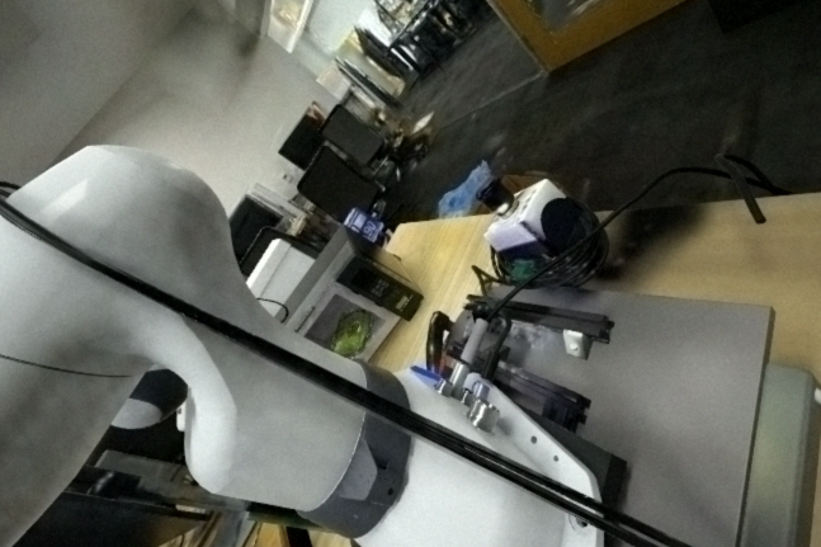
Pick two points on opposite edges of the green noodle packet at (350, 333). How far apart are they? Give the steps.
Physical span ≈ 13.0 cm
Opposite edges: (345, 352), (357, 309)
Apparent span = √((357 - 345)² + (352 - 309)²) = 45 px
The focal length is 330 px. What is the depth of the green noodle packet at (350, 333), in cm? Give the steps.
Depth = focal length · physical span / apparent span = 330 · 13.0 / 45 = 95.3 cm
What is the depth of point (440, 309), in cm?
86.7
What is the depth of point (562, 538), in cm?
22.1
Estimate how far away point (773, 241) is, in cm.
27.1
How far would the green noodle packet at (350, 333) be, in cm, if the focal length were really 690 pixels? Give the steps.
Depth = focal length · physical span / apparent span = 690 · 13.0 / 45 = 199.3 cm
